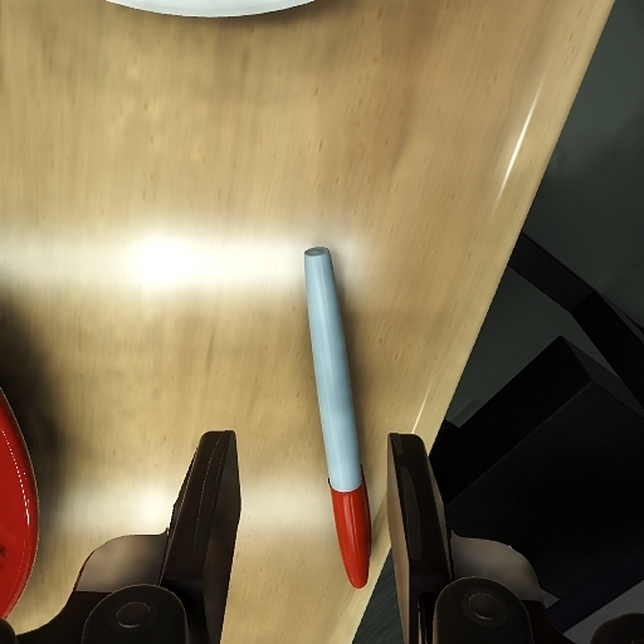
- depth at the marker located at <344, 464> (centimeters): 20
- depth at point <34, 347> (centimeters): 19
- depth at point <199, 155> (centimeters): 16
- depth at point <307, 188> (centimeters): 16
